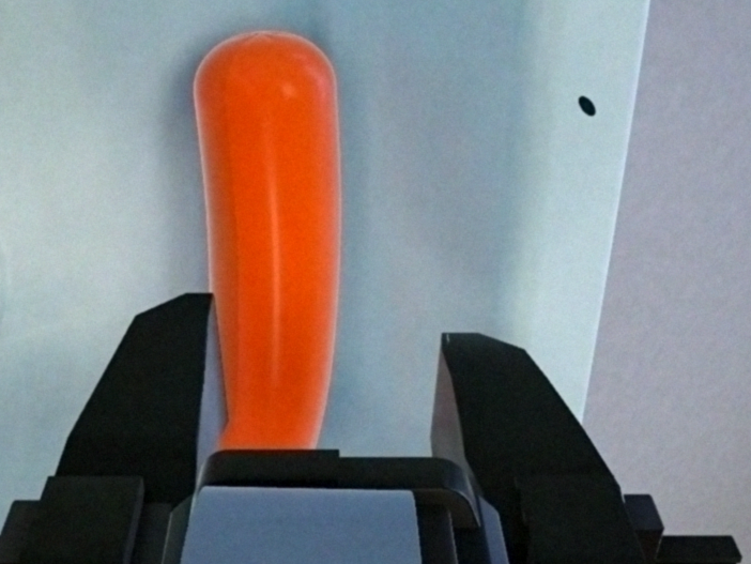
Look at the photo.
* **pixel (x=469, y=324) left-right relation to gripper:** right
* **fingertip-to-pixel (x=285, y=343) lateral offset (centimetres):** 0.8 left
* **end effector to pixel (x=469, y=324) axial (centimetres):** 2.4
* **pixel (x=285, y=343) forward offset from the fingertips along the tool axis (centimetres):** 2.6
